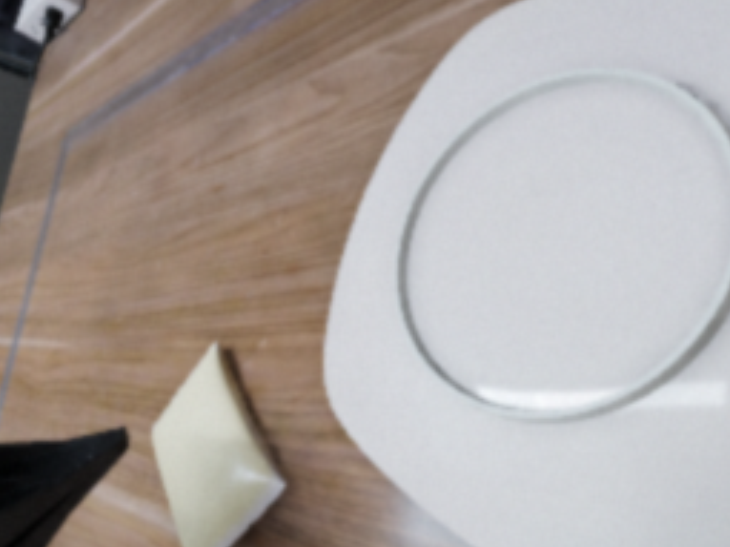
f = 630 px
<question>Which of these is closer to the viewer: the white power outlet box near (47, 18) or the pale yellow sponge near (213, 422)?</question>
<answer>pale yellow sponge</answer>
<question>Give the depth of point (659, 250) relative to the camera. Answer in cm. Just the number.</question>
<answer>19.3</answer>
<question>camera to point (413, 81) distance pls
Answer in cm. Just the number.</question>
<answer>32.3</answer>
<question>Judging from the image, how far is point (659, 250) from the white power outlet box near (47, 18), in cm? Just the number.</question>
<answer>84.2</answer>
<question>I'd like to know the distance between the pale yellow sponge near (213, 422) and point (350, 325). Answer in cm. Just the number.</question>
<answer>10.8</answer>
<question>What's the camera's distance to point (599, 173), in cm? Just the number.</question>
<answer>21.3</answer>
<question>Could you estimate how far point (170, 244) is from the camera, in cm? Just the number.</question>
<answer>45.6</answer>
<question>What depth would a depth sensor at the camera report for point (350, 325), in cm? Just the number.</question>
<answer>28.5</answer>
